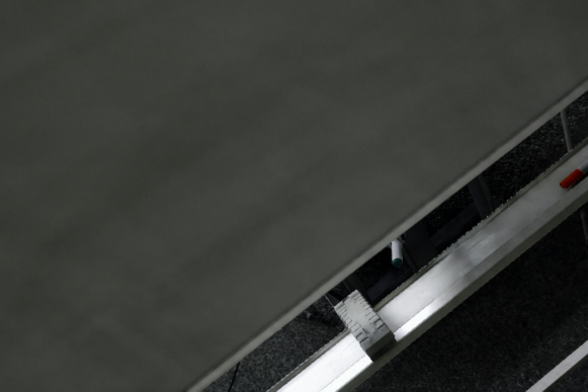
A gripper closing on the whiteboard eraser located at (357, 310) needs an opening of about 0.05 m.
